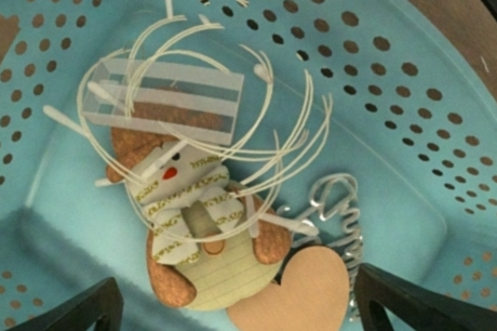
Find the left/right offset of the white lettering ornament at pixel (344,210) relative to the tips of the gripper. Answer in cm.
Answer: right: 6.2
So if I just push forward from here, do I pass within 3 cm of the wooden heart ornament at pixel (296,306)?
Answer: No.
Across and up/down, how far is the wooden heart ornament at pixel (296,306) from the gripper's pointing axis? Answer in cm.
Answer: right: 3.6, then down: 5.0
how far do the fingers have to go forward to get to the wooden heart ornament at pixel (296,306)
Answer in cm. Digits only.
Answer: 3.4
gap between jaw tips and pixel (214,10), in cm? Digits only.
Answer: 12.6
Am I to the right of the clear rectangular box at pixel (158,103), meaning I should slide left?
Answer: Yes.
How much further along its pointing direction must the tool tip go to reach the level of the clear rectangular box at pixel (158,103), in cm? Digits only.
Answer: 4.6
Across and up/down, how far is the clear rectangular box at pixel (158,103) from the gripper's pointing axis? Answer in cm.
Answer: left: 3.4, then up: 6.2
